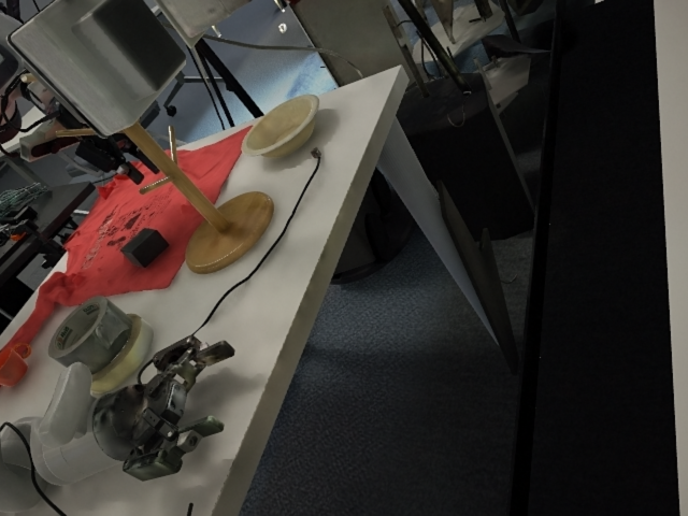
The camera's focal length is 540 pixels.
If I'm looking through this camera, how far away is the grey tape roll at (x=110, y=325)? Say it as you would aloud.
seventy-one centimetres

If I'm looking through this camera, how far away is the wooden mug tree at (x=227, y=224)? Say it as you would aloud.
eighty-three centimetres

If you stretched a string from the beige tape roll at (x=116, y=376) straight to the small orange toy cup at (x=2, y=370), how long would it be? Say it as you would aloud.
twenty-eight centimetres

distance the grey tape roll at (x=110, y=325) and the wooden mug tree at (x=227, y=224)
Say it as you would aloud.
twenty-two centimetres

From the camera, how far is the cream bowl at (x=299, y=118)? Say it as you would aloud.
ninety-eight centimetres

